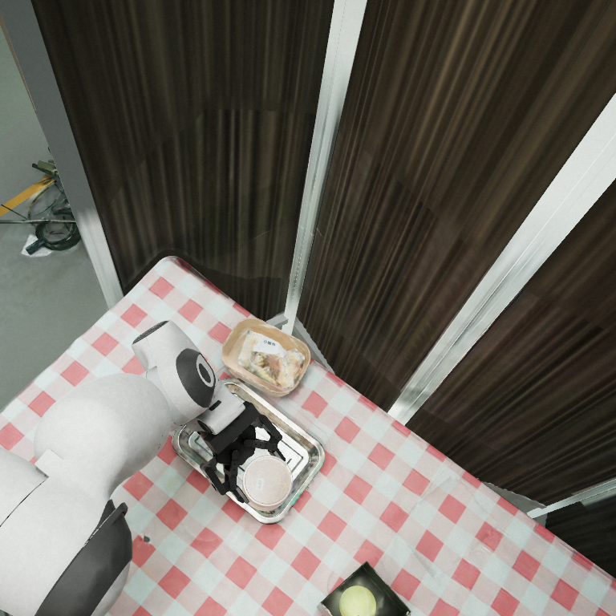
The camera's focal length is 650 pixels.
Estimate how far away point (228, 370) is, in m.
1.291
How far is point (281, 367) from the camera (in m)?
1.247
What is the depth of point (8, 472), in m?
0.562
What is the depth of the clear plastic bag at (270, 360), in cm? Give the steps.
Actual span ~ 8.0 cm
Edge pixels: (262, 380), (278, 342)
Span in the image = sqrt((278 - 262)**2 + (380 - 342)**2) = 41 px
Depth = focal length * actual span / span in the image = 650 * 8.0 / 41 = 126.8 cm
